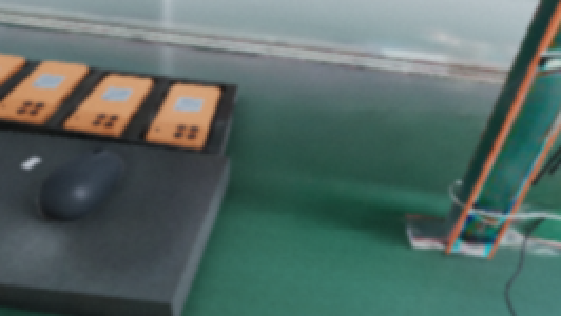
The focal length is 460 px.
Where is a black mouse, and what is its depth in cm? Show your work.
Pixel: (79, 182)
Opposite edges: (42, 216), (118, 155)
Size in the image = √((118 − 42)² + (216 − 155)²) = 97 px
Physical size ≈ 10.1 cm
Distance from the camera = focal length × physical size ÷ size in the image = 460 × 10.1 ÷ 97 = 47.9 cm
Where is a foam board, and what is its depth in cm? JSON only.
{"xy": [70, 270], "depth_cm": 40.4}
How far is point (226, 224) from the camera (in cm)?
51.4
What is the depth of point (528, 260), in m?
0.498
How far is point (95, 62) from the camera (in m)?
0.814
